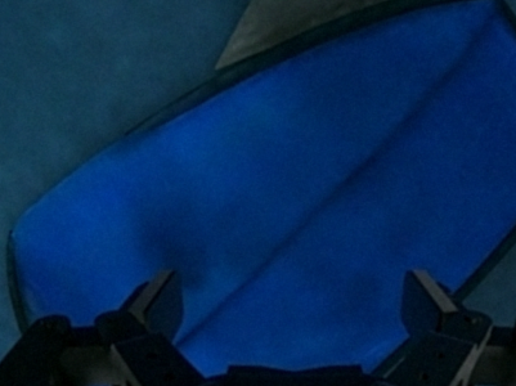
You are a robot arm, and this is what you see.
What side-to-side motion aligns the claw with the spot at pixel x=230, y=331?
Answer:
left: 2.8cm
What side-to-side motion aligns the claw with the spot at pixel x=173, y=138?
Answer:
left: 4.9cm
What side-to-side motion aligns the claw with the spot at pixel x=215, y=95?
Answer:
left: 3.1cm
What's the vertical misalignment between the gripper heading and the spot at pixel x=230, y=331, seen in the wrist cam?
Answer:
down: 3.1cm
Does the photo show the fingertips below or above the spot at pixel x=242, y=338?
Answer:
above
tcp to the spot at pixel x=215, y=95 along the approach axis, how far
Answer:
1.7cm
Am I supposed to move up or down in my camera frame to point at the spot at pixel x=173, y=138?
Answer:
up
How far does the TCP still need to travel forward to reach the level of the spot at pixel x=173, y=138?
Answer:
1.6cm
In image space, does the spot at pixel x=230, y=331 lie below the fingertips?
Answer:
yes
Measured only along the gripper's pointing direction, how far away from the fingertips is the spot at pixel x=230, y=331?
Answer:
1.8cm
